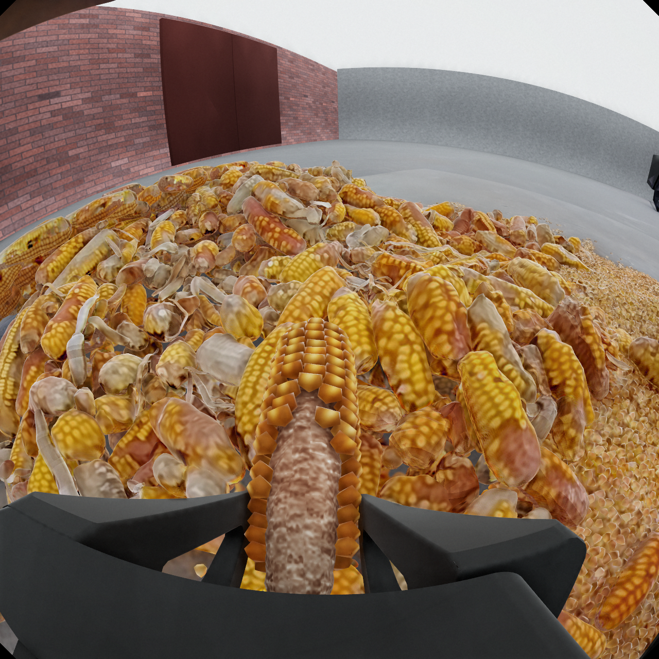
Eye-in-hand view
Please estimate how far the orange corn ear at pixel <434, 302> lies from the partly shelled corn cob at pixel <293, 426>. about 13 cm
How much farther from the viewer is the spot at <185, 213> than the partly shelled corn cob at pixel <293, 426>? about 34 cm
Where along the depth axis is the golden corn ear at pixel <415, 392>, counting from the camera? about 19 cm
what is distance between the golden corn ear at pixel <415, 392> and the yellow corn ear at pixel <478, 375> about 5 cm
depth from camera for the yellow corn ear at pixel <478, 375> about 15 cm
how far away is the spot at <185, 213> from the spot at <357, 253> about 30 cm
